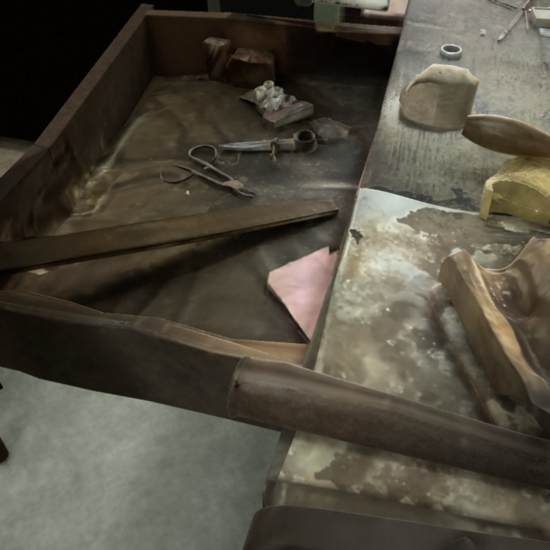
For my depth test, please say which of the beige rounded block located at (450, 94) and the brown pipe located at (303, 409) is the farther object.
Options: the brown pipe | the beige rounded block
the beige rounded block

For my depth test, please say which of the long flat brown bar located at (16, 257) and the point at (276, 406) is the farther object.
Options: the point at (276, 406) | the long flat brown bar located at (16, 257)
the long flat brown bar located at (16, 257)

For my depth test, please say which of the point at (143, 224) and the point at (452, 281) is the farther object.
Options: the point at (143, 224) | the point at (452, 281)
the point at (143, 224)

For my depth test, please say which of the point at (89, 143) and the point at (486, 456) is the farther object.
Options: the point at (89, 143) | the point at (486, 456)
the point at (89, 143)

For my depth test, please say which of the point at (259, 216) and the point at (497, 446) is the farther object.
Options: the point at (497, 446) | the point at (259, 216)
the point at (259, 216)

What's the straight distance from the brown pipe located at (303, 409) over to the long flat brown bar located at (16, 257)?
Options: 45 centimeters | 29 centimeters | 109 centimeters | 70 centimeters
29 centimeters

